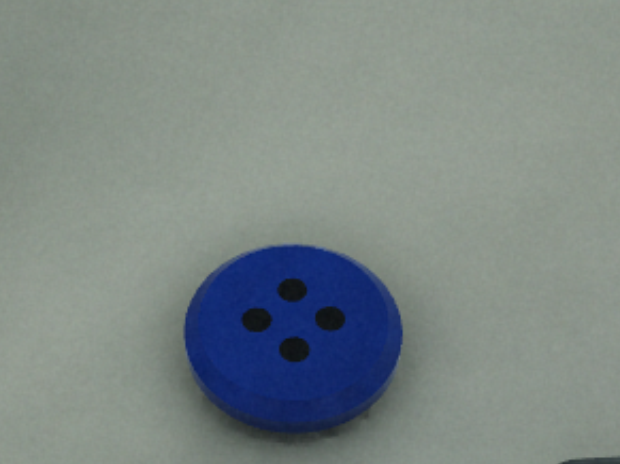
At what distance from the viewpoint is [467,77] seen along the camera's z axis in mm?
163

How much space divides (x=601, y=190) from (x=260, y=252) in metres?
0.041

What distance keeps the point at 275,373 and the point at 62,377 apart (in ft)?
0.074

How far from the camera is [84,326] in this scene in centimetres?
13.8

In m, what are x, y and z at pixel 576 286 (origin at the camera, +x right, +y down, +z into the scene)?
(0.029, 0.006, 0.143)

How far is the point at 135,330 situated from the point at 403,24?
0.057 metres

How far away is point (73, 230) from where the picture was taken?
14.6 centimetres

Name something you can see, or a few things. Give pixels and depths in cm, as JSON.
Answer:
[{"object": "blue disc", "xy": [288, 316], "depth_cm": 13.3}]

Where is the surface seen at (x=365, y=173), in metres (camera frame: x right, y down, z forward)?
(0.006, -0.007, 0.153)

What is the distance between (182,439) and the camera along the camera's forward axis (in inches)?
5.10

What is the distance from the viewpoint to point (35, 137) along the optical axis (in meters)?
0.155

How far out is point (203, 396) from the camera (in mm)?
133

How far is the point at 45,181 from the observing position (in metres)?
0.151

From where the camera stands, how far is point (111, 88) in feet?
0.527
